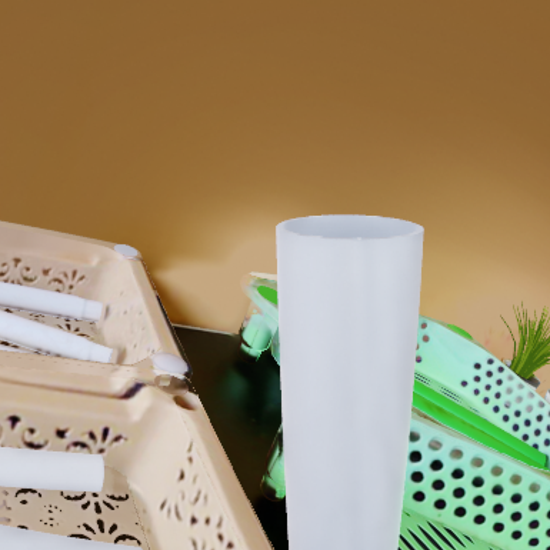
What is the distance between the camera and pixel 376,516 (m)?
0.071 metres
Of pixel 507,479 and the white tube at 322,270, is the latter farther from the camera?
No
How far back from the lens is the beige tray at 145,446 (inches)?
10.4 inches
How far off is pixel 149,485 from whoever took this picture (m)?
0.248 metres
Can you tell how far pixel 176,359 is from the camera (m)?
0.297 metres
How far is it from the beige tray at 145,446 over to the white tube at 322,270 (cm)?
23.3 centimetres
